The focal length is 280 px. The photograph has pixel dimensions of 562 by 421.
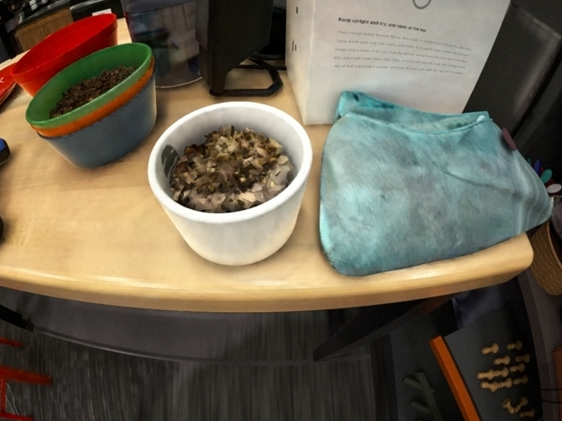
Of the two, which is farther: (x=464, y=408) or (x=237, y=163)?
(x=464, y=408)

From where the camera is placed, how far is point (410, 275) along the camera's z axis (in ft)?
0.511

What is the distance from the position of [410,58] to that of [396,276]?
16.1 cm

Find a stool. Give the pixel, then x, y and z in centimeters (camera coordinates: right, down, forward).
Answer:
(26, 377), at (-107.7, 70.5, 69.5)

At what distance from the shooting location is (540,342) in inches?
12.24

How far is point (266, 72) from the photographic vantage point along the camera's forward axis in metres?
0.281

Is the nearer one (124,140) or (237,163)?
(237,163)

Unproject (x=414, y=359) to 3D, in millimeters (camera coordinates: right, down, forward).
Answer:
(528, 597, 931)

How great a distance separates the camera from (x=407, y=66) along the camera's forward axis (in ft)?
0.610

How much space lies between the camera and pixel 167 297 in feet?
0.498

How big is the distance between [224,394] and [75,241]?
40.79 inches

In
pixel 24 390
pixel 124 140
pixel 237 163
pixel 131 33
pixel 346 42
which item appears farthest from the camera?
pixel 24 390

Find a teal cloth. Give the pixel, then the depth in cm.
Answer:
(466, 178), 16.3 cm

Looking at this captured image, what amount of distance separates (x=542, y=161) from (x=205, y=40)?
0.720 meters

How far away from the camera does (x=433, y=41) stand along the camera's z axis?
0.543 feet

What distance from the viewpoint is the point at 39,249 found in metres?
0.156

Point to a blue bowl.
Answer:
(105, 143)

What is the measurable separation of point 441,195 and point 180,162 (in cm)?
15.6

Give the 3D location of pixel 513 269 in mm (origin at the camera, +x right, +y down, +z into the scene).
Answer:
(175, 45, 160)

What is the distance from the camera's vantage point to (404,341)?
977mm
